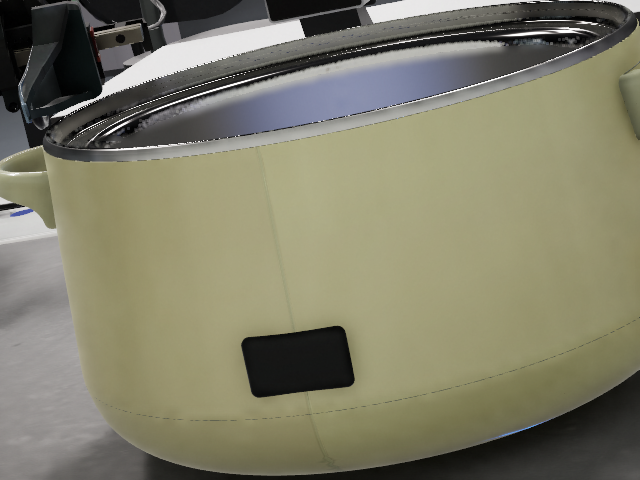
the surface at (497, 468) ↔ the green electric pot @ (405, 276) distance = 8.2 centimetres
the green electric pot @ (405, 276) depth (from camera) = 68.2 centimetres
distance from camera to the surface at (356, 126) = 67.4 centimetres
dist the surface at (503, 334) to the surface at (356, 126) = 8.9 centimetres
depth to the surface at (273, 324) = 69.1 centimetres
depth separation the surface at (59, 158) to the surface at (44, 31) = 38.1 centimetres
